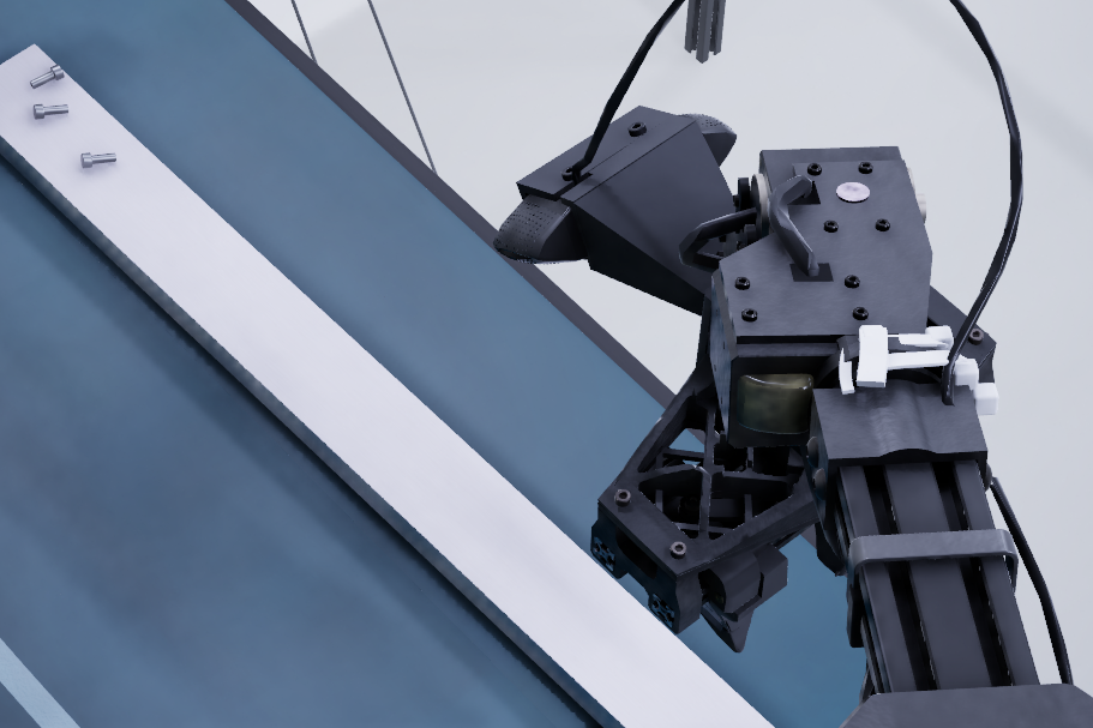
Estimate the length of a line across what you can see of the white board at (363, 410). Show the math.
Actual size: about 4.7 cm
Opposite edges: (320, 458), (394, 377)
Apparent size = sqrt((394 - 320)^2 + (458 - 377)^2) = 110 px
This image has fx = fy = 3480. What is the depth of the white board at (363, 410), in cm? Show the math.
Distance = focal length * actual size / apparent size = 3480 * 4.7 / 110 = 148.7 cm
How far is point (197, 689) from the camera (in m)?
1.392
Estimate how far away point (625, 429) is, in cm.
147.6
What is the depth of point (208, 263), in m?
1.505
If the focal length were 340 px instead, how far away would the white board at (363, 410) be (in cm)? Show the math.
Distance = focal length * actual size / apparent size = 340 * 4.7 / 110 = 14.5 cm
